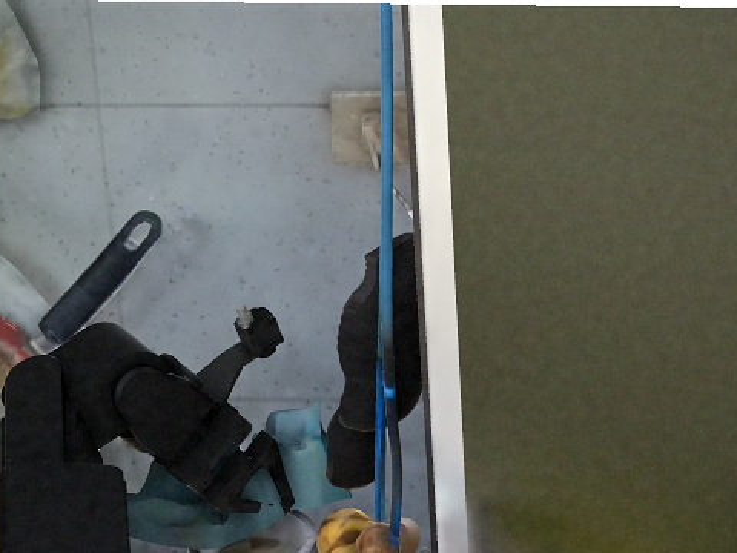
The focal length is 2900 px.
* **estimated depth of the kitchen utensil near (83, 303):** 2.51 meters
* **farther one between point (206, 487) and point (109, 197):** point (109, 197)
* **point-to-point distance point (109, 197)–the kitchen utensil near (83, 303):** 0.13 meters
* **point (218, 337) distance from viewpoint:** 2.65 meters
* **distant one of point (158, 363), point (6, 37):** point (6, 37)
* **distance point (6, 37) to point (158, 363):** 0.49 meters
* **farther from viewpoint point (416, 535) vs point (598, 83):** point (416, 535)
